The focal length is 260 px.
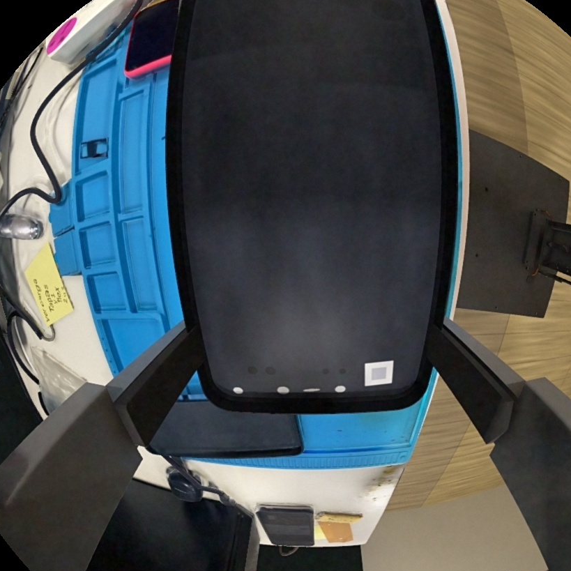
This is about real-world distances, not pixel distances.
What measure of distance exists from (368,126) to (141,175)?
0.167 metres

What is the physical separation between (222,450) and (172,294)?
0.167 meters

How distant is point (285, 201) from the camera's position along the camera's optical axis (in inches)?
2.62

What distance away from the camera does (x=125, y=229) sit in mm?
176

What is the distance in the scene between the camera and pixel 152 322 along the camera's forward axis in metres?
0.198

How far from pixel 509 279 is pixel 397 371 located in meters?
0.800

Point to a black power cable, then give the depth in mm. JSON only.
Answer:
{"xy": [51, 199], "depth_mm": 165}

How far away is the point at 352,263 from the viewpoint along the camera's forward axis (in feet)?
0.228

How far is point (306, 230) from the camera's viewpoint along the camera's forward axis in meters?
0.068

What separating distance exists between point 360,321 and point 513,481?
59mm

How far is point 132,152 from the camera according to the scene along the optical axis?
0.527 ft

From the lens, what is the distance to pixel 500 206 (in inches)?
20.68

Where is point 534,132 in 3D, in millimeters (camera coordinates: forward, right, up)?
(695, 1157, 802)

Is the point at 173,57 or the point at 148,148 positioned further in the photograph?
the point at 148,148

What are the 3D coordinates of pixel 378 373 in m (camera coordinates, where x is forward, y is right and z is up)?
(0.079, 0.031, -0.029)

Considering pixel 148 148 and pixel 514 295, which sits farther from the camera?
pixel 514 295

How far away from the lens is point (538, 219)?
19.61 inches

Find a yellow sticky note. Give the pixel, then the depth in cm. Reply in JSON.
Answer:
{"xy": [51, 284], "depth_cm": 20.1}

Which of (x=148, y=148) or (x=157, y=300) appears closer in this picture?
(x=148, y=148)
